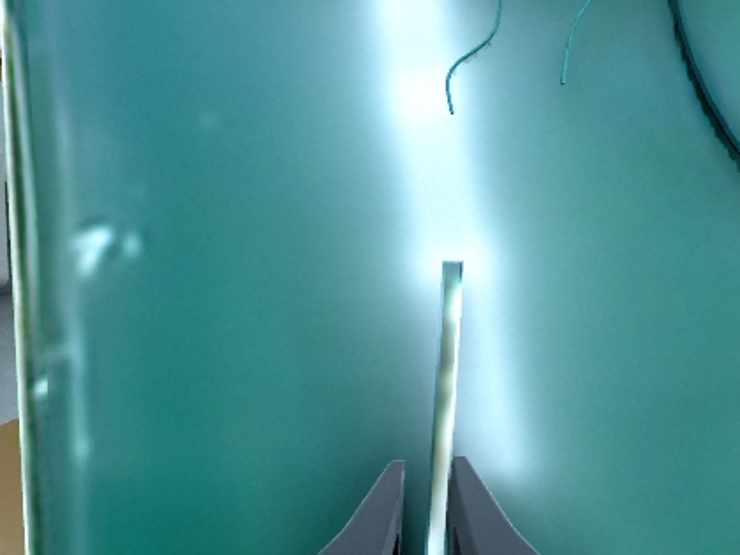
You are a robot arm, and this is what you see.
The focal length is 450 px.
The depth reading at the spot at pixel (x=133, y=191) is 136 mm.
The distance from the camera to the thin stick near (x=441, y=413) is 107 mm.
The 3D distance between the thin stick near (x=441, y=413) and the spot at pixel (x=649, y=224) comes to 74 mm.
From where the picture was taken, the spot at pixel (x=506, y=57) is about 128 mm away.
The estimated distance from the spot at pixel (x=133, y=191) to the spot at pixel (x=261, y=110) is 41 mm.
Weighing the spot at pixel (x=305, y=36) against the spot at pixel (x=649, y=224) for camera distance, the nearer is the spot at pixel (x=649, y=224).
